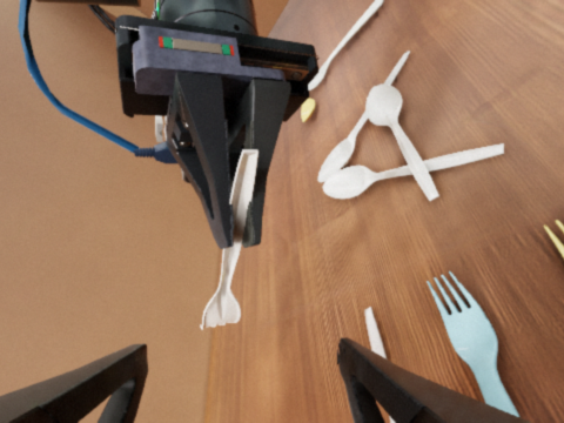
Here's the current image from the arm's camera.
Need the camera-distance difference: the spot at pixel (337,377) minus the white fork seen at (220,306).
61 millimeters
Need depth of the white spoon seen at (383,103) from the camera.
332 millimeters
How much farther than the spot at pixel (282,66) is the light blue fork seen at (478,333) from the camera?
28 millimeters
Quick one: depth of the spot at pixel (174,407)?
398 millimeters
